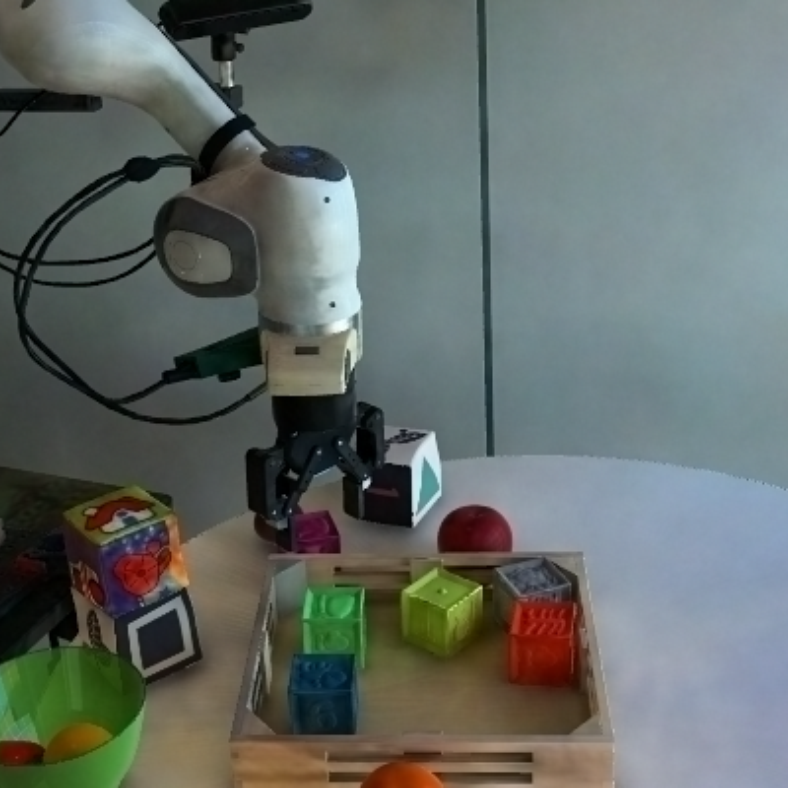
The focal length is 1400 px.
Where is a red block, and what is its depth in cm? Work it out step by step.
Position in the image: (550, 641)
Edges: (541, 601), (541, 685)
Span in the image = 685 - 601 = 84 px
Actual span ~ 7.3 cm
Depth = focal length * actual span / span in the image = 1400 * 7.3 / 84 = 121.7 cm
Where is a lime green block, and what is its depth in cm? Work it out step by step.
Position in the image: (440, 623)
Edges: (401, 596), (482, 630)
Span in the image = sqrt((482 - 401)**2 + (630 - 596)**2) = 88 px
Actual span ~ 8.5 cm
Depth = focal length * actual span / span in the image = 1400 * 8.5 / 88 = 135.2 cm
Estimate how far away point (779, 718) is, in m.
1.170
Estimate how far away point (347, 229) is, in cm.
113.0
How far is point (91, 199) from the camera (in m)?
1.121
